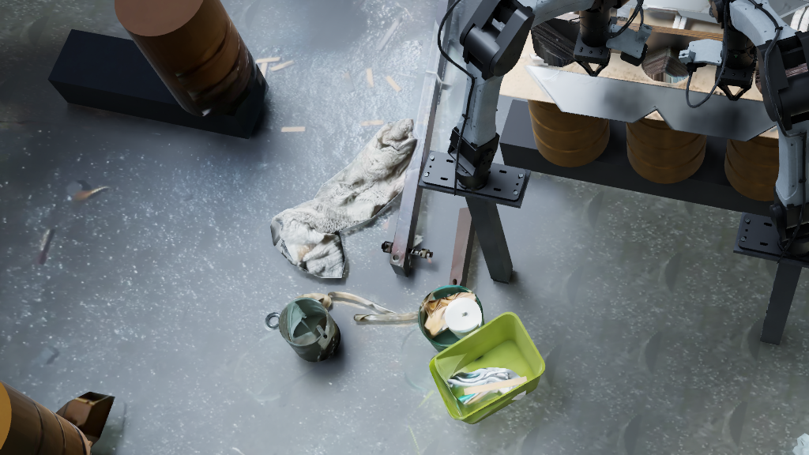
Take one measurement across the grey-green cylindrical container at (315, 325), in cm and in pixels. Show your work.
Actual span: about 11.7 cm
Opposite edges: (289, 345), (330, 314)
Apparent span = sqrt((330 - 289)^2 + (345 - 314)^2) = 51 px
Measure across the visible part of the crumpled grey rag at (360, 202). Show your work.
Actual span: about 39.9 cm
Opposite edges: (289, 262), (416, 157)
Apparent span = sqrt((416 - 289)^2 + (262 - 157)^2) = 165 px
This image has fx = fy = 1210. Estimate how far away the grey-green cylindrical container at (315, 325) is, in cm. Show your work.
Depth = focal length * actual span / apparent span = 1210 * 11.7 / 51 = 277.6 cm
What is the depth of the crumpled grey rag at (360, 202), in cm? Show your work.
Depth = focal length * actual span / apparent span = 1210 * 39.9 / 165 = 292.6 cm
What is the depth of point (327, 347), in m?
2.805
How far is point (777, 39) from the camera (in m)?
1.910
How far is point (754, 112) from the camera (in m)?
2.342
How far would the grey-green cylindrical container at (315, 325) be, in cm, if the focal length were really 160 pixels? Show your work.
Depth = focal length * actual span / apparent span = 160 * 11.7 / 51 = 36.7 cm
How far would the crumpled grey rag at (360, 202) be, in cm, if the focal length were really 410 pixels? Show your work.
Depth = focal length * actual span / apparent span = 410 * 39.9 / 165 = 99.1 cm
